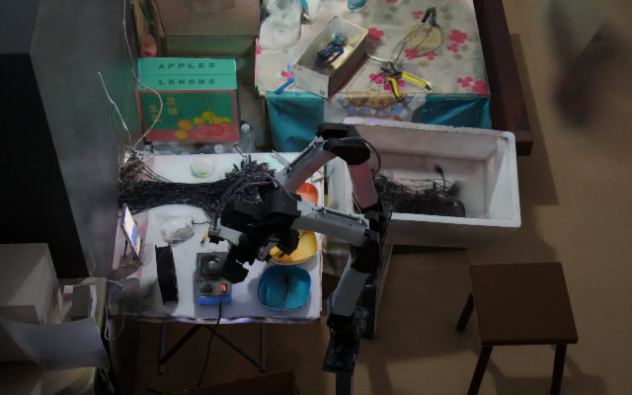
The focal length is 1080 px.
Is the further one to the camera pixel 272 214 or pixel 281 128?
pixel 281 128

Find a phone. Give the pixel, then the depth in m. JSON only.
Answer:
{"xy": [126, 217], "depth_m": 2.921}

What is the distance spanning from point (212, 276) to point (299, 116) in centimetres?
79.2

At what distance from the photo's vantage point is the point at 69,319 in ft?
8.238

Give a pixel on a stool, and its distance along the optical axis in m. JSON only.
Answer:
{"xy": [540, 312], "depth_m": 3.138}

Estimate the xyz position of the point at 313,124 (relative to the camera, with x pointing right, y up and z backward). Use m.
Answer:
(-0.008, 0.239, -3.562)

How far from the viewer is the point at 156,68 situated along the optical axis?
3.616 meters

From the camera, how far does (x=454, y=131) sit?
343.7cm

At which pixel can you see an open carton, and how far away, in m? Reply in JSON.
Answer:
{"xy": [315, 72], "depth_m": 3.374}

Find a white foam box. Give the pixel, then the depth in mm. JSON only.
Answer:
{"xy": [488, 185], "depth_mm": 3614}

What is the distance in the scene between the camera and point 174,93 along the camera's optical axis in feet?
11.664

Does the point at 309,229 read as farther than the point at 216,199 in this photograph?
No

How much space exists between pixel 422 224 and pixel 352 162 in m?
0.600

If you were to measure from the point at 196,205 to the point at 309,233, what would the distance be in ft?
1.151

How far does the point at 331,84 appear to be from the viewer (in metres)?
3.401

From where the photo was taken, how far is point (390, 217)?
10.255 feet

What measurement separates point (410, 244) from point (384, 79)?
0.539 meters

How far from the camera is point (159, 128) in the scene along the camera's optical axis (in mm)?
3669

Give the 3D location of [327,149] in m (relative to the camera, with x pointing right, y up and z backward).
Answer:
(0.029, 0.121, -2.735)

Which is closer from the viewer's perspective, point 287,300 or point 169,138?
point 287,300

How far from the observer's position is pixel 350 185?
3291 millimetres
